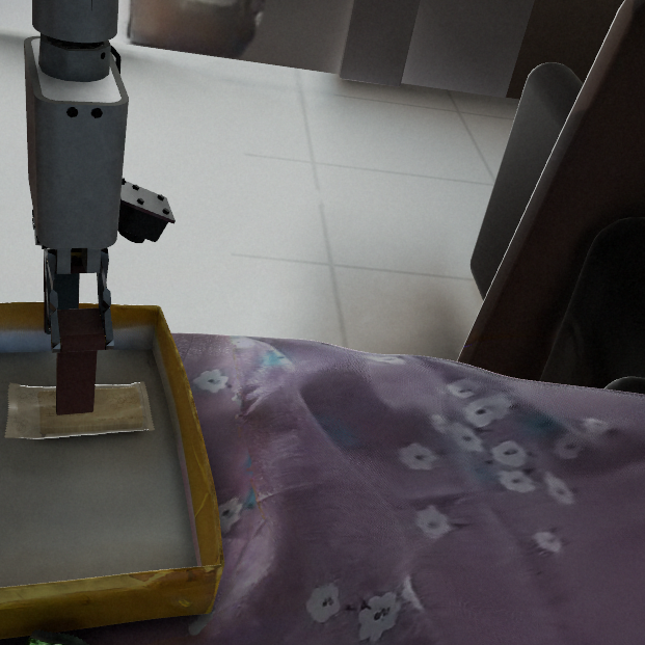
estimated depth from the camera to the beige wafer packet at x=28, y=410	58.1 centimetres
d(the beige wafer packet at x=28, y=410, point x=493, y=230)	178.3 centimetres
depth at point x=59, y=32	42.9 centimetres
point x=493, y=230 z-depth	223.4 centimetres
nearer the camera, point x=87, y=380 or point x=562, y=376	point x=87, y=380
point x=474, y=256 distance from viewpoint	236.2 centimetres
